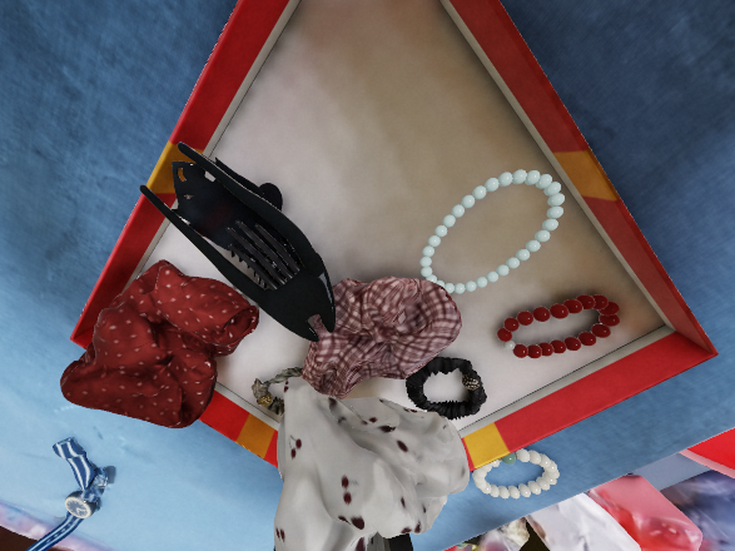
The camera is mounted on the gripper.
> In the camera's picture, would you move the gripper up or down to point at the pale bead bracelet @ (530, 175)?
Up.
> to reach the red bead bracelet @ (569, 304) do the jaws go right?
Yes.
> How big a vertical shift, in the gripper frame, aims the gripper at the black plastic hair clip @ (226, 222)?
Up by 4.6 in.
